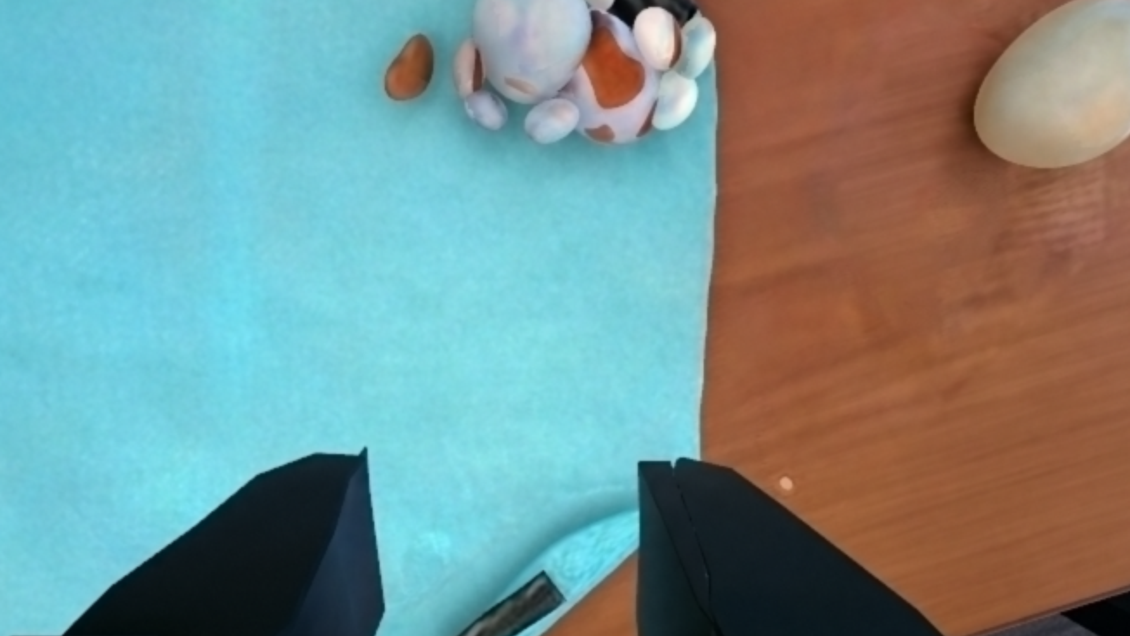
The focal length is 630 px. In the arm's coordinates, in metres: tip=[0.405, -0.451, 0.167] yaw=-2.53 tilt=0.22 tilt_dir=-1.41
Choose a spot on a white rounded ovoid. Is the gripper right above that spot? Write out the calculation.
White rounded ovoid: pixel (1091, 78)
Spot straight below the gripper: (483, 372)
Offset right in the image ≈ 0.162 m
Offset up in the image ≈ 0.083 m
Image right, in the arm's axes = (cos(yaw), sin(yaw)) = (cos(-2.53), sin(-2.53)) = (-0.819, -0.574)
Image up, in the arm's axes = (-sin(yaw), cos(yaw)) = (0.574, -0.819)
Move = offset right × image right + offset up × image up = 0.162 × (-0.819, -0.574) + 0.083 × (0.574, -0.819) = (-0.085, -0.161) m
New position = tip + move = (0.405, -0.451) + (-0.085, -0.161) = (0.320, -0.612) m
Length of the move = √((-0.085)² + (-0.161)²) = 0.182 m
Lined up (within 0.02 m)? 0.182 ≥ 0.02, so no
